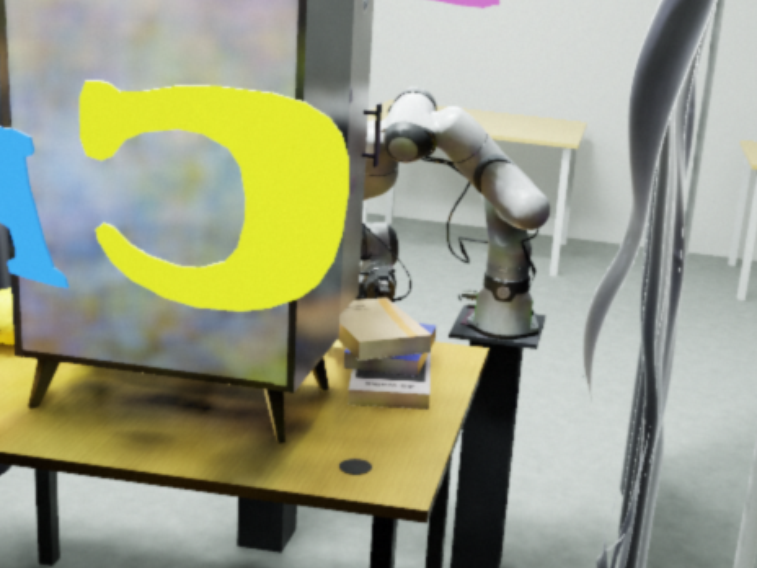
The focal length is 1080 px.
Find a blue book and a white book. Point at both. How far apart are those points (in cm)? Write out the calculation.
Blue book: pixel (415, 366), depth ≈ 235.7 cm
White book: pixel (415, 389), depth ≈ 229.9 cm
Difference in the image plane ≈ 4.5 cm
Depth difference = 235.7 − 229.9 = 5.8 cm
Distance = √(difference in the image plane² + depth difference²) = √(4.5² + 5.8²) = 7.3 cm
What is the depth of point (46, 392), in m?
2.194
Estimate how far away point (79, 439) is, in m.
2.015
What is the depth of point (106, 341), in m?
2.043
